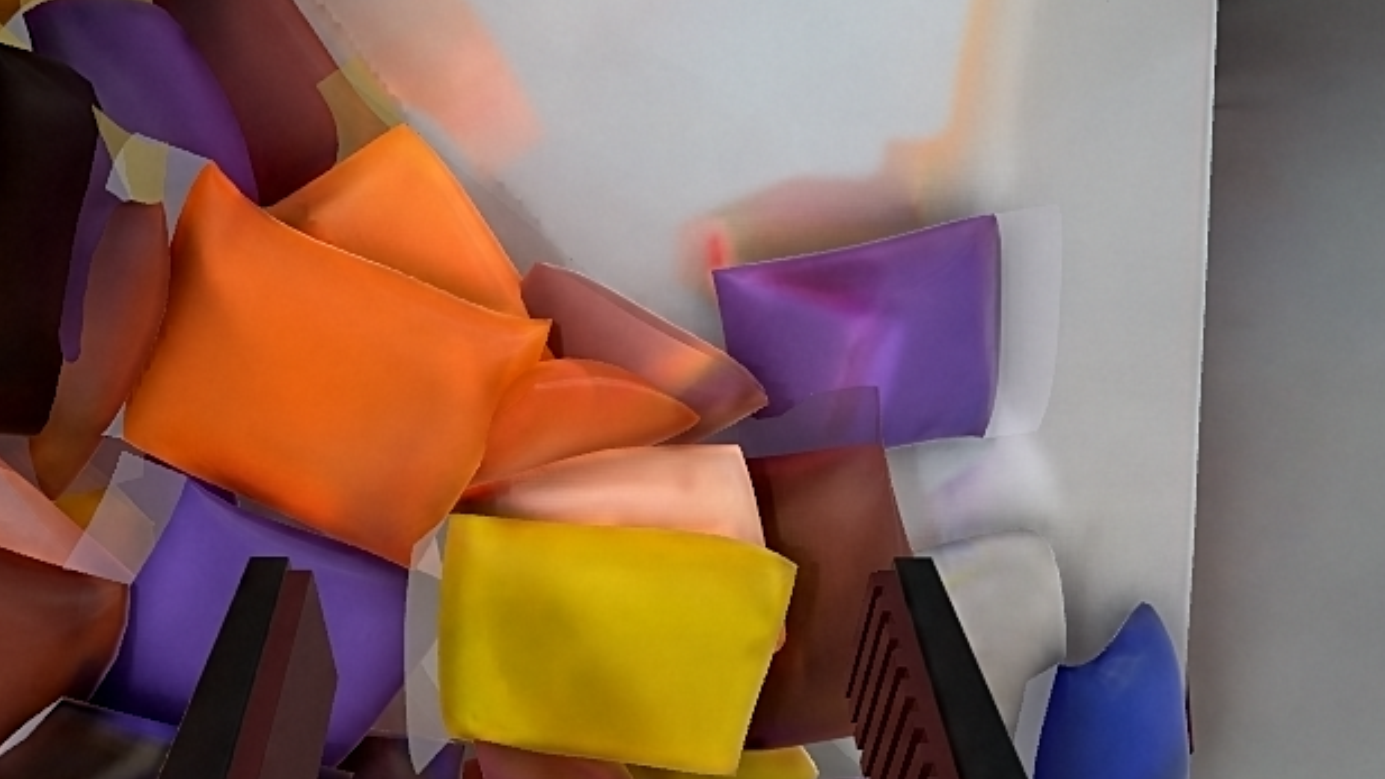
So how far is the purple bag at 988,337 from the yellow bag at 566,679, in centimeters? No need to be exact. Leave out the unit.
11
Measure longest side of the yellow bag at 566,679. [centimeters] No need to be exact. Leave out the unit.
7
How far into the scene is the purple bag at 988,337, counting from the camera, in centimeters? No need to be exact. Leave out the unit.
21
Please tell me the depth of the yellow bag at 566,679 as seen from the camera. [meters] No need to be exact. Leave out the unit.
0.20
